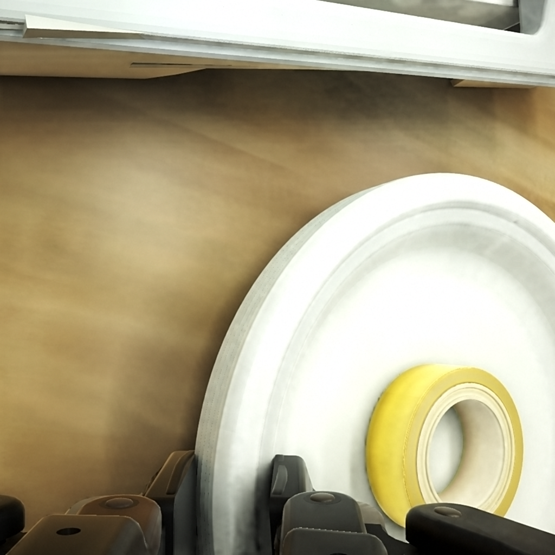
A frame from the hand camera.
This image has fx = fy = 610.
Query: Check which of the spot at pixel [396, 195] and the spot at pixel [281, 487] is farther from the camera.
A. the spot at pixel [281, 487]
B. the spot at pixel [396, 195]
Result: B
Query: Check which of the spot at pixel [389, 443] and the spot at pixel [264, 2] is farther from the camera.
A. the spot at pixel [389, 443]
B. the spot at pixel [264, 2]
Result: A
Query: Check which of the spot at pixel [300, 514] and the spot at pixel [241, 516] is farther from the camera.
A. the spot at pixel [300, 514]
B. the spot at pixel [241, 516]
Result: B
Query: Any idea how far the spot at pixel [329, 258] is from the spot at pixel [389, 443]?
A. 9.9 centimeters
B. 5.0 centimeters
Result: B
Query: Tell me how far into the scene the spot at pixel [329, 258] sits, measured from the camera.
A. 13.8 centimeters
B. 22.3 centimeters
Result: A
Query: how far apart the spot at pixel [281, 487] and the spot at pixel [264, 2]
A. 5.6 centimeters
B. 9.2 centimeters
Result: B
